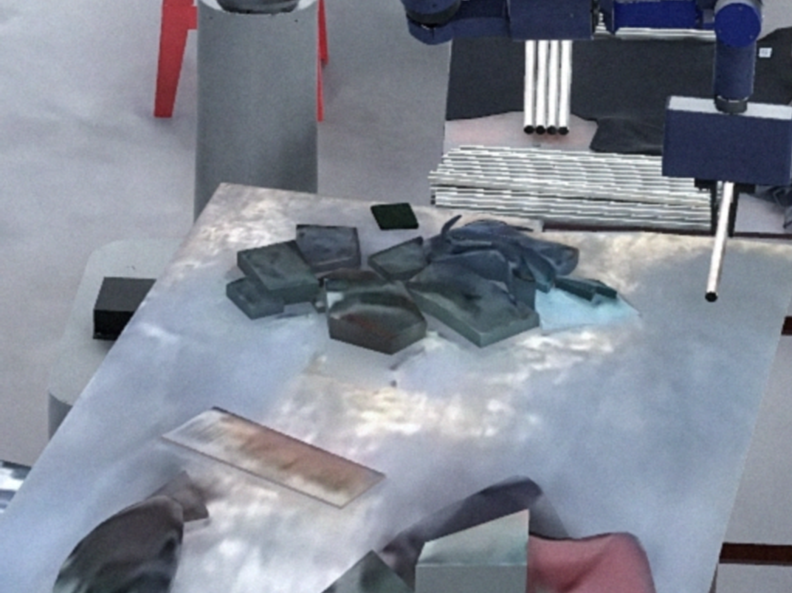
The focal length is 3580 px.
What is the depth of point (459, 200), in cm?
443.9
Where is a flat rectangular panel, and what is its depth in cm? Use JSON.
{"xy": [223, 435], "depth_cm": 386.5}
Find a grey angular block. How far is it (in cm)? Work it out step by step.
Location: (476, 589)
Edges: (415, 571), (526, 576)
Span in the image = √((526 - 415)² + (576 - 571)²) = 111 px
Actual span ≈ 11.2 cm
Depth = focal length × actual span / span in the image = 3580 × 11.2 / 111 = 361.2 cm
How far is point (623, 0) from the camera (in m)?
4.028
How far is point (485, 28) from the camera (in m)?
4.049
